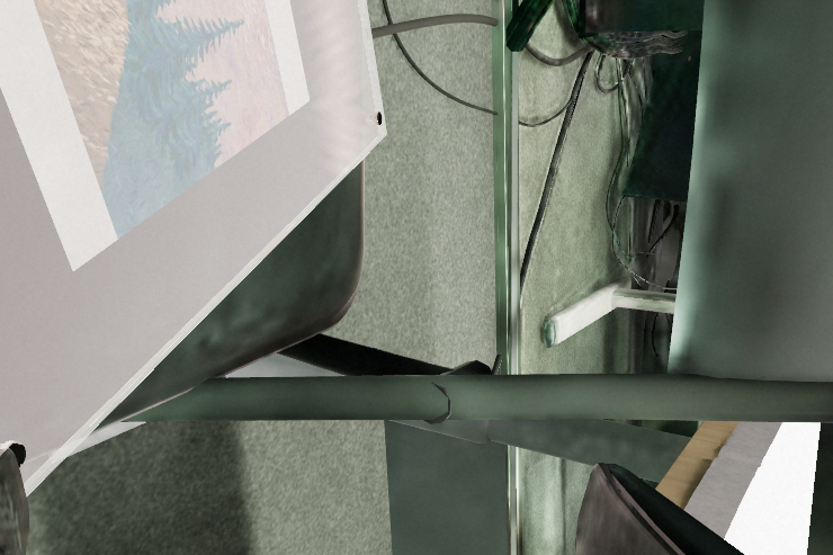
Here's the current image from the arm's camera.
how far in front of the tool tip is the spot at pixel (821, 6), along the approach
No need to be exact.
26 centimeters.
What would it take, sideways and vertically, for the arm to point at the spot at pixel (821, 6)? No need to be exact.
Roughly 21 centimeters right and 2 centimeters up.
